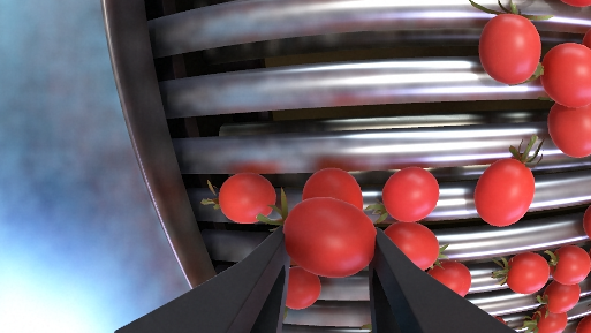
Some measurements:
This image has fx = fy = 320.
The alignment correction needed for the loose red cherry tomatoes at column 578, row 83 in the gripper frame is 91mm right and 61mm up.
The depth of the grey steel rail at column 159, row 160 is 129mm.
With respect to the gripper tips, the lateral displacement of the grey steel rail at column 159, row 160 is 75mm left.
